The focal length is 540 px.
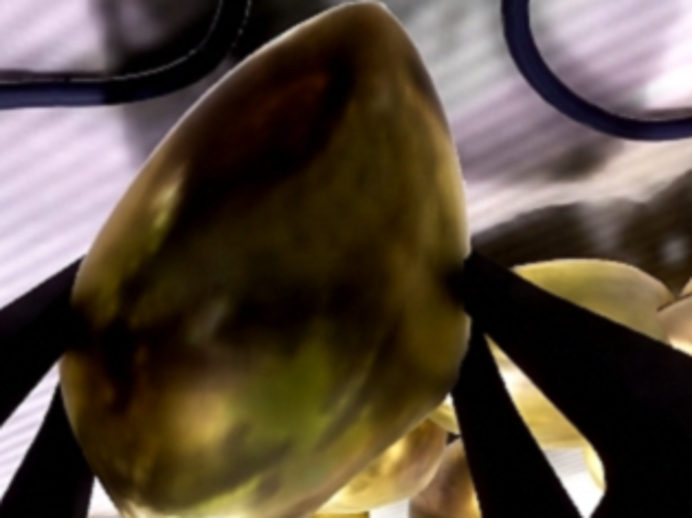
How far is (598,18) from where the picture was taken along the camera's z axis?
4.75 inches

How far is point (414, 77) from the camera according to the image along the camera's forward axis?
0.090m

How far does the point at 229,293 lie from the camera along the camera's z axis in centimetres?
7.9

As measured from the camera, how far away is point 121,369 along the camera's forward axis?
0.080 m

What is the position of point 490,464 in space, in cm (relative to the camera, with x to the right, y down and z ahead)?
(2.3, 3.4, 10.0)

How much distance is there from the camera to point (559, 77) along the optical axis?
0.410ft

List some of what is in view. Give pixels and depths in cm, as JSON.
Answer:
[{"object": "dark navy power cord", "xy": [534, 71], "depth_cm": 12.0}, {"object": "gold ornament", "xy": [304, 251], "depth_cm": 8.1}]

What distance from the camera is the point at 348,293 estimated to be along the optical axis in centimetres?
8.4

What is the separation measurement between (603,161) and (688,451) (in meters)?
0.113

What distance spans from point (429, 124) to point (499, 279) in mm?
28

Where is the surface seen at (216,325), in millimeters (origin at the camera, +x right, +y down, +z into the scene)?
(-20, 9, 79)

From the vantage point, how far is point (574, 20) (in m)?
0.120

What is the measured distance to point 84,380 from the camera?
83 mm
